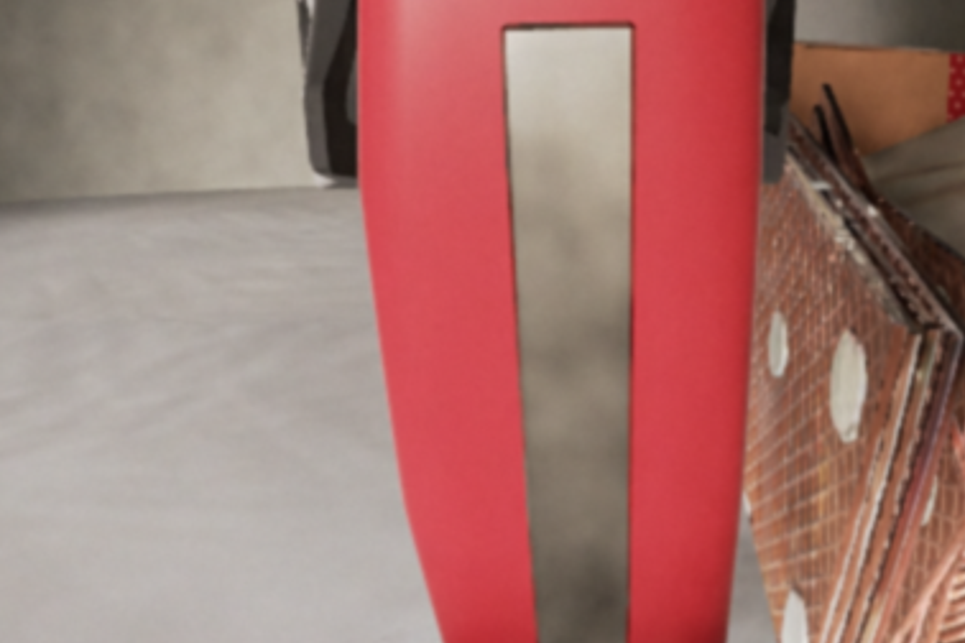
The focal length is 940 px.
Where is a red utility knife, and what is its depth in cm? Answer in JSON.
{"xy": [578, 110], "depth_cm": 6.2}
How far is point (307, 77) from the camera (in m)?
0.140
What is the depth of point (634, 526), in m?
0.080
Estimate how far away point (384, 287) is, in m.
0.069
